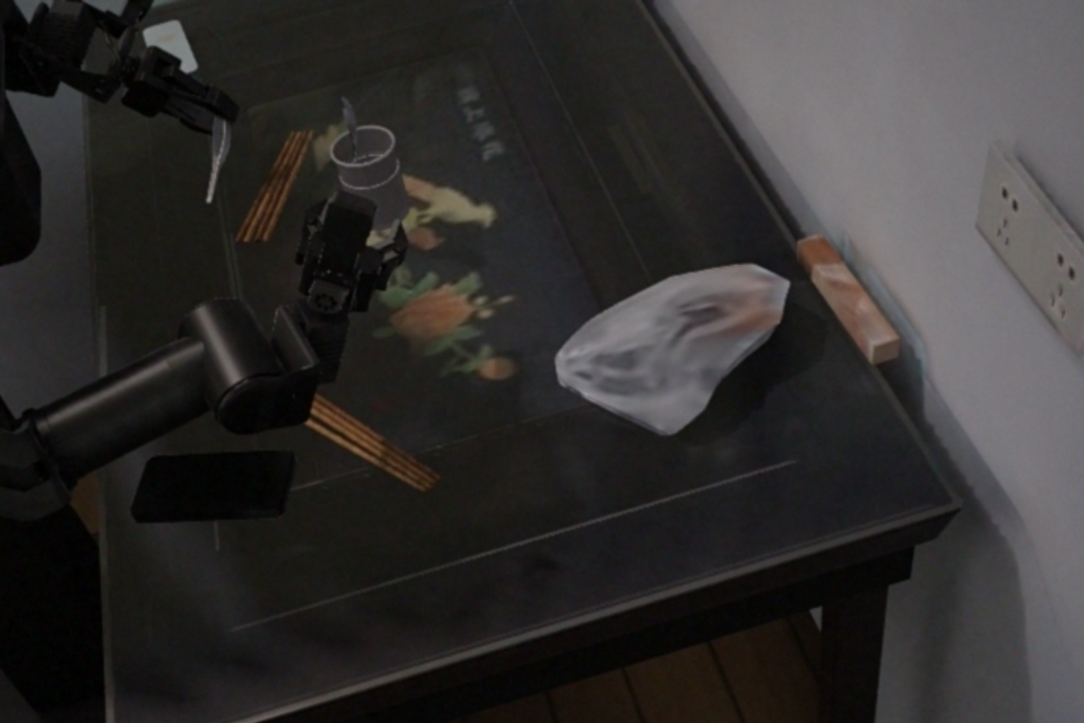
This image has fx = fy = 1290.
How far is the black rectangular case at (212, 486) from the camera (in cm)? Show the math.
Actual size ≈ 17.5 cm
Edges: (137, 489), (292, 483)
Apparent size = √((292 - 137)² + (489 - 483)²) = 155 px
Depth = focal length · actual size / apparent size = 1290 · 17.5 / 155 = 145.6 cm
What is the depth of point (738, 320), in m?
1.388
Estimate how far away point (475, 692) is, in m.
1.320
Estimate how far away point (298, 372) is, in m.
1.203
